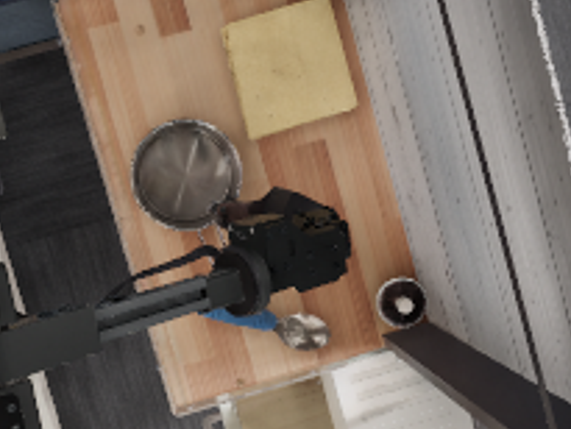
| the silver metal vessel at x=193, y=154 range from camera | 90 cm |
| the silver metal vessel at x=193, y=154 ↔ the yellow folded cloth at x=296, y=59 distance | 13 cm |
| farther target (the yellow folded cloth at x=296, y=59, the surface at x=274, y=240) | The yellow folded cloth at x=296, y=59 |
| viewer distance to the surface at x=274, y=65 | 90 cm |
